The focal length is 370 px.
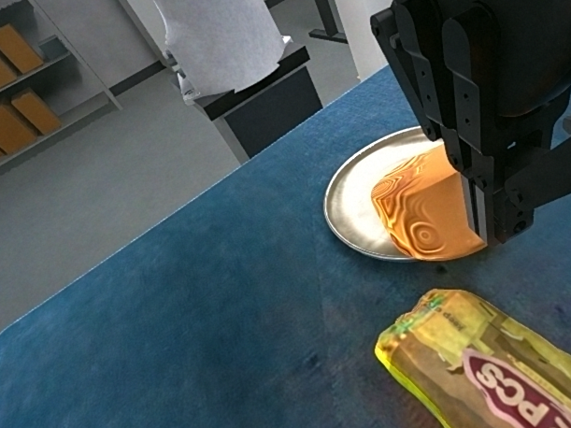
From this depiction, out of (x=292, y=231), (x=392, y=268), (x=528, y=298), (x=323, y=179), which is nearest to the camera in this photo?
(x=528, y=298)

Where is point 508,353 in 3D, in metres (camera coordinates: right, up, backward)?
(0.085, -0.053, -0.132)

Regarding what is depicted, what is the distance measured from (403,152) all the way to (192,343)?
214 mm

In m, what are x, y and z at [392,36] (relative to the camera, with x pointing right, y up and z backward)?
(0.043, 0.071, -0.141)

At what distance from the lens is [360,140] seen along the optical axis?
13.55 inches

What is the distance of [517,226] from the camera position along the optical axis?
143mm

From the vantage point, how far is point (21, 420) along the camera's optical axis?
0.29 meters

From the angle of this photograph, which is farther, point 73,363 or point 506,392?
point 73,363

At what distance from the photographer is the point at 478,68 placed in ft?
0.29

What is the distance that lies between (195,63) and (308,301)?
388 millimetres

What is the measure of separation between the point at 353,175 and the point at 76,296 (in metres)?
0.26

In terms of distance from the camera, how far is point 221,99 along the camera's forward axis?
513 mm

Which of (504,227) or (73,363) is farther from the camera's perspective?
(73,363)

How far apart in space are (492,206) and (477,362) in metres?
0.06

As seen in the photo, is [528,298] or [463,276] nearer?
[528,298]

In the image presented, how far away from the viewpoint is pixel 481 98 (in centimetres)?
9.5

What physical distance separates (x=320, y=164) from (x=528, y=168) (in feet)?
0.83

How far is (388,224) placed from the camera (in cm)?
21.4

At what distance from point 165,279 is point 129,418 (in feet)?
0.34

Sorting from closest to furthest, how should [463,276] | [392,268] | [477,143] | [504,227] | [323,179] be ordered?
[477,143] → [504,227] → [463,276] → [392,268] → [323,179]

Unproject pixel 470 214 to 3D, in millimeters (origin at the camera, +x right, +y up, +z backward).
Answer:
(83, 0, -154)

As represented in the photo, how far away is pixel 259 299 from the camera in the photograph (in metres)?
0.27

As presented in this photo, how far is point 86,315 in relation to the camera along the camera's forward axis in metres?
0.34
